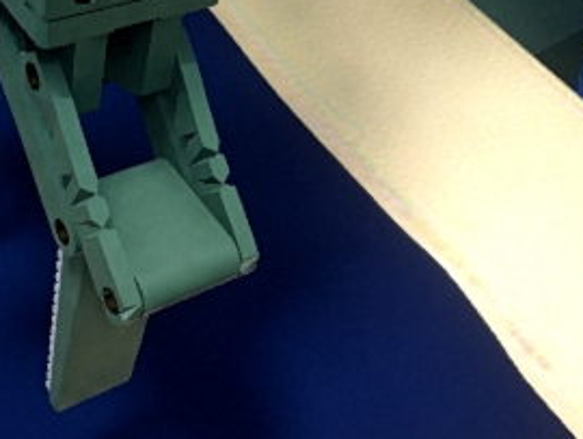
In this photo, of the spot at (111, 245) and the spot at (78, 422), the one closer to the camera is the spot at (111, 245).
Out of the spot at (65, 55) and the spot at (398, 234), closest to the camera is the spot at (65, 55).
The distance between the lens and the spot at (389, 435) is 311 mm.
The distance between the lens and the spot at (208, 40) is 426 mm.
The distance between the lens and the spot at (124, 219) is 202 mm.
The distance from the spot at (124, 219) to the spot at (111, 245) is 13 mm.
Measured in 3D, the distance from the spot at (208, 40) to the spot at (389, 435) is 196 mm.
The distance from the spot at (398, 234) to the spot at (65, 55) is 199 mm.
